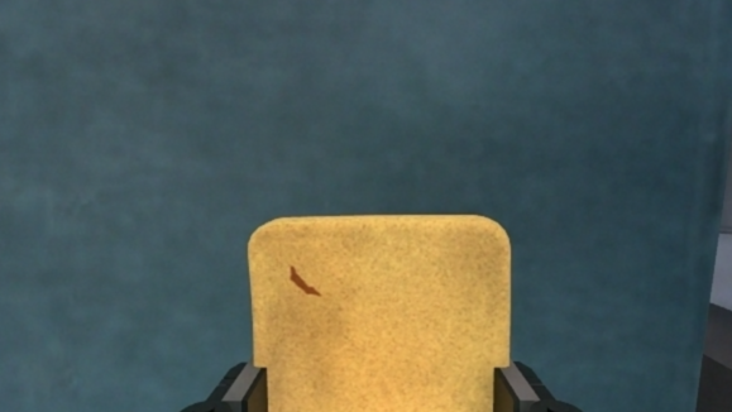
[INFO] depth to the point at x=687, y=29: 22.4 cm.
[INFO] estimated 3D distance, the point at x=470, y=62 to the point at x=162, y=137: 17.2 cm.
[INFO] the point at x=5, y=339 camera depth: 25.0 cm.
